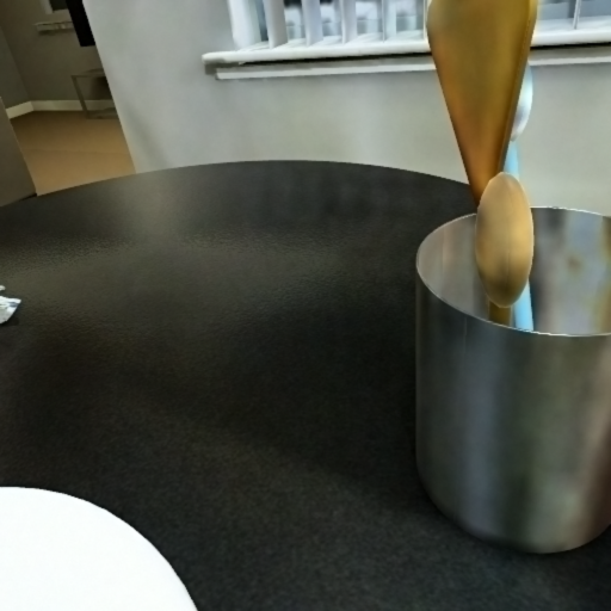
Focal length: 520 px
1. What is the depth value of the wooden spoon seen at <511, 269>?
18.8 cm
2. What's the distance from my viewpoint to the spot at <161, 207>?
78.2 cm
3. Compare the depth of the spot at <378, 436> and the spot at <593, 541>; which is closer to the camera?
the spot at <593, 541>
